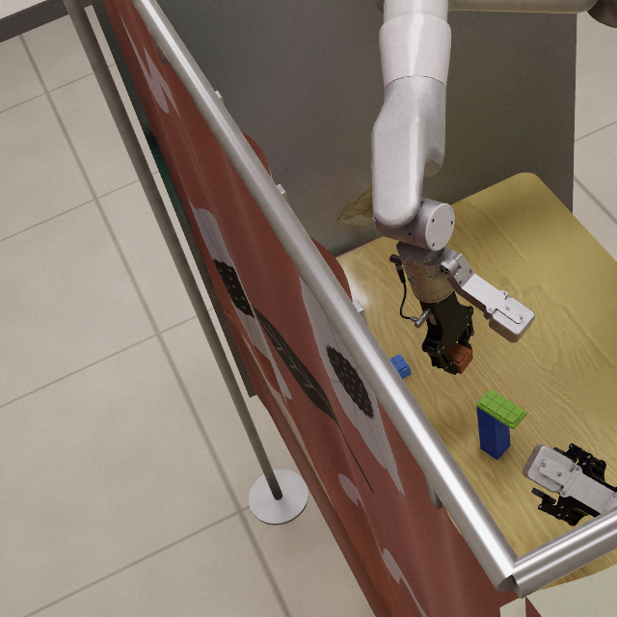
> Compare the spot at pixel 411,161 with the green long plate at pixel 502,405: which one is closer to the camera?
I'd say the spot at pixel 411,161.
> Can you tell if the dark blue brick at pixel 497,450 is more than 3 metres away from the camera?
no
> What's the depth of the spot at pixel 541,559 in this frame?
Looks like 0.50 metres.
> Camera distance of the spot at pixel 166,239?
Roughly 1.72 metres from the viewpoint.
> Estimate the camera's range to the spot at pixel 453,265.
Depth: 1.28 metres.
> Say the depth of the spot at pixel 411,241.
It's about 1.26 metres away.
> Measured from the camera, is the spot at pixel 523,557 farther than the spot at pixel 321,267?
no
> Could you work out the distance between the green long plate at pixel 502,405 and the dark blue brick at pixel 497,450?
I'd say 0.10 metres.
